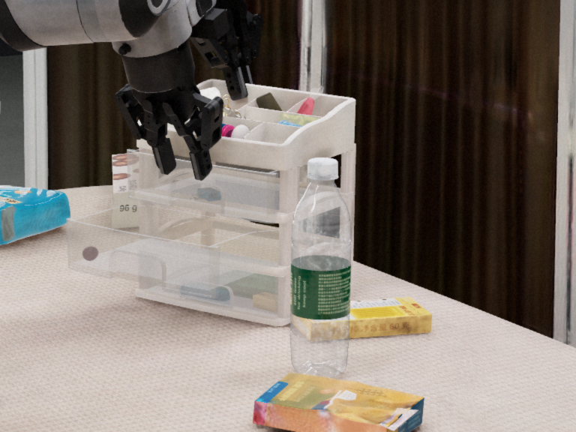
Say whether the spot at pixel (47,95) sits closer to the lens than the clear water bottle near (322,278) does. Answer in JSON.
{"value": false}
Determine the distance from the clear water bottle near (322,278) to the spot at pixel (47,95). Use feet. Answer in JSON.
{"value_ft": 4.0}
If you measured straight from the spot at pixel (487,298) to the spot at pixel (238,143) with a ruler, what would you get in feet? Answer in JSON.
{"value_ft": 2.6}
